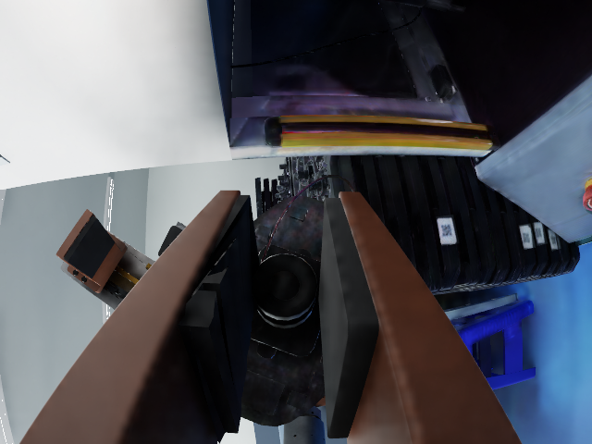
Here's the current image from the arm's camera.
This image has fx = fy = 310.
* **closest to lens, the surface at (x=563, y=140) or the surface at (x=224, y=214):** surface at (x=224, y=214)
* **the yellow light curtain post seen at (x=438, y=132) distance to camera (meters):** 0.31
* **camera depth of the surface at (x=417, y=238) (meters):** 0.34
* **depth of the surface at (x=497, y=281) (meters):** 0.35
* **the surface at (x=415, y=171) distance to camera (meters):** 0.35
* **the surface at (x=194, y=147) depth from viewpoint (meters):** 0.27
